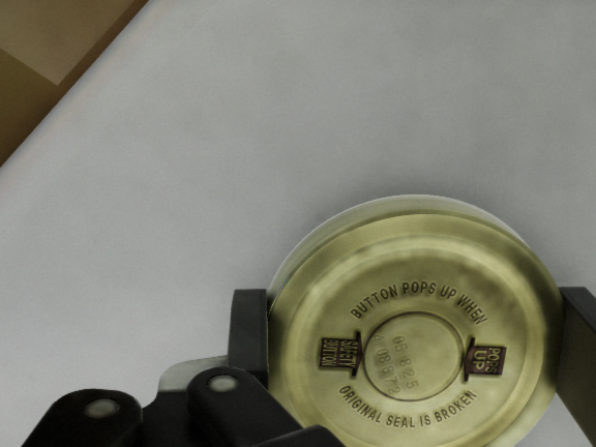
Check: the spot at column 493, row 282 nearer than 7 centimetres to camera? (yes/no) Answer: No.
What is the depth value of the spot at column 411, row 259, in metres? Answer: 0.152 metres.
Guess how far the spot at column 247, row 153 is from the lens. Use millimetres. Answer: 182 millimetres.
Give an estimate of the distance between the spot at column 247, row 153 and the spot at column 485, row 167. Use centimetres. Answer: 5.8 centimetres.
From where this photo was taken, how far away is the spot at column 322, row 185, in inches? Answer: 7.3 inches.
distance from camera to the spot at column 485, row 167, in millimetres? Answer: 183 millimetres.
